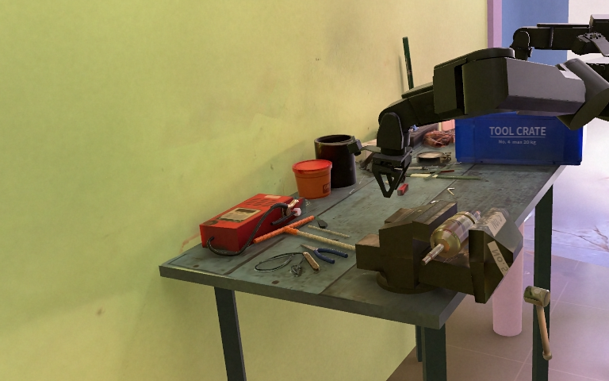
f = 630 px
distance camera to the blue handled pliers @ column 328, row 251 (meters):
1.45
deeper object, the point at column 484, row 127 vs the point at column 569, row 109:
point at column 484, row 127
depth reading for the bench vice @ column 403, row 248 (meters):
1.18
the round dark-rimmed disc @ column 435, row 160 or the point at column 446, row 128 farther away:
point at column 446, row 128
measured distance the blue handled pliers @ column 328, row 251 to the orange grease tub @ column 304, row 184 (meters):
0.42
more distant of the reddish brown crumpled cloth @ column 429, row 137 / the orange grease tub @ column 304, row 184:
reddish brown crumpled cloth
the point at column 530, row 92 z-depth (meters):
1.11
